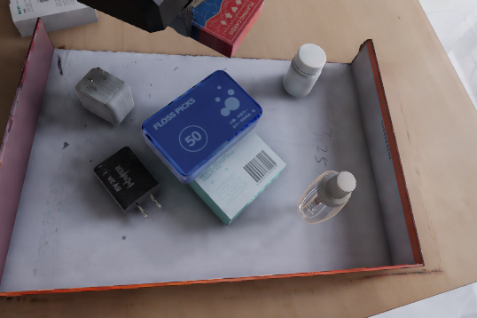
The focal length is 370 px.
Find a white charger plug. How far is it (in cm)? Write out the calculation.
Position in the image: (113, 102)
Endpoints: (79, 81), (131, 109)
Apparent size = √((131 − 79)² + (109 − 81)²) = 59 px
Actual size ≈ 5.2 cm
Depth = focal length × actual size / apparent size = 370 × 5.2 / 59 = 32.6 cm
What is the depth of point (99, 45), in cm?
39.4
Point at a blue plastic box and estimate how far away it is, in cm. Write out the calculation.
Position in the image: (191, 118)
Endpoints: (159, 158), (242, 88)
Apparent size = √((242 − 159)² + (158 − 88)²) = 109 px
Actual size ≈ 9.2 cm
Depth = focal length × actual size / apparent size = 370 × 9.2 / 109 = 31.2 cm
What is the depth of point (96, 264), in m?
0.299
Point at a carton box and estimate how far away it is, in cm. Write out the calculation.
Position in the image: (251, 155)
Endpoints: (207, 204), (269, 148)
Apparent size = √((269 − 207)² + (204 − 148)²) = 84 px
Actual size ≈ 7.3 cm
Depth = focal length × actual size / apparent size = 370 × 7.3 / 84 = 32.2 cm
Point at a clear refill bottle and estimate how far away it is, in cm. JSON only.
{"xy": [308, 200], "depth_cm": 31.8}
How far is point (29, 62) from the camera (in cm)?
32.3
